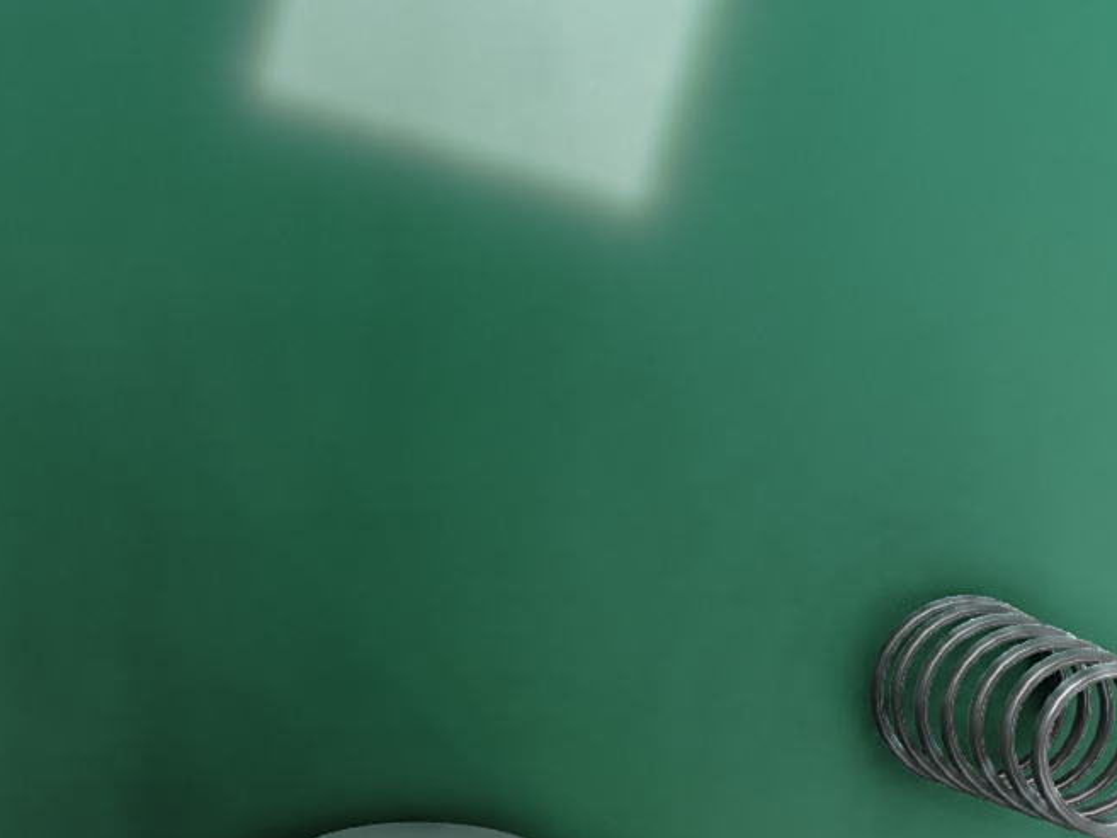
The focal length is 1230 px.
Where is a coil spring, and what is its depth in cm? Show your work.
Location: (1071, 648)
Edges: (1011, 808), (1072, 635)
Size in the image = √((1072 − 1011)² + (808 − 635)²) = 183 px
Actual size ≈ 1.5 cm
Distance = focal length × actual size / size in the image = 1230 × 1.5 / 183 = 10.1 cm
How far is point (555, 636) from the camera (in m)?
0.121
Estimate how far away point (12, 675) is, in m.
0.121
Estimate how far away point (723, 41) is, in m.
0.118
